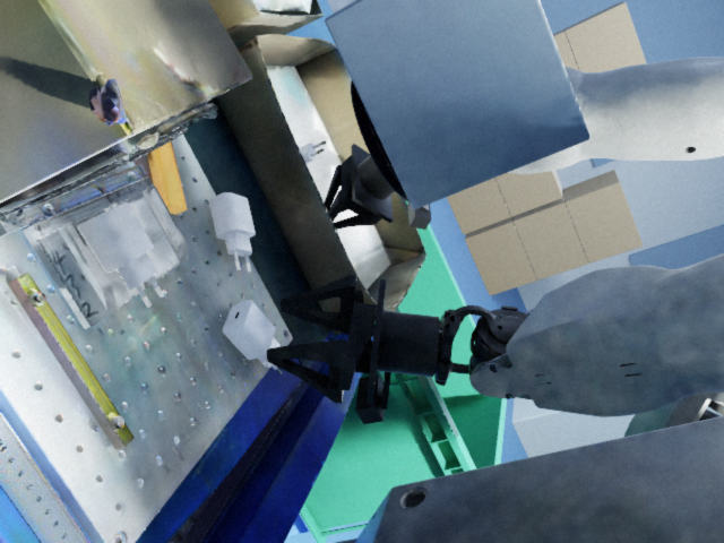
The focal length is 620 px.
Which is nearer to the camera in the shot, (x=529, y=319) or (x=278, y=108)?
(x=529, y=319)

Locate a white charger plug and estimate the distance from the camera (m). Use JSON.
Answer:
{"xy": [259, 329], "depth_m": 0.597}

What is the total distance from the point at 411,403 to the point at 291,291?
48.0 cm

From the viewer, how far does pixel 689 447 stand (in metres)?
0.56

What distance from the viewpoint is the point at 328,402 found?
844mm

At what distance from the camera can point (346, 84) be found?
92.7 centimetres

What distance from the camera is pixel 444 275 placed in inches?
57.67

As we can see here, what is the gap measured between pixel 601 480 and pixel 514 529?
9.2cm

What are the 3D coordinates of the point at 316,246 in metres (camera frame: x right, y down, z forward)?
(-0.057, -0.031, 0.771)

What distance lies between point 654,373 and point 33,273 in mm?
443

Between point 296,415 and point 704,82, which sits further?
point 296,415

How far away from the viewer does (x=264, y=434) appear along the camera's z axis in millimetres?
737

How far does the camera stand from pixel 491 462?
130.4cm

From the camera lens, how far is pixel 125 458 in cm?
44.7

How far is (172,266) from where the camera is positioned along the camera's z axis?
54.9 centimetres

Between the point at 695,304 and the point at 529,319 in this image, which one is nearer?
the point at 695,304

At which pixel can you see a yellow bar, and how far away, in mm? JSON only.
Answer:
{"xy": [119, 432], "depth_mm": 438}

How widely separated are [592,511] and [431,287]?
0.96 m

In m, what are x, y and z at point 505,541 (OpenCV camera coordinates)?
(0.127, 0.239, 0.553)
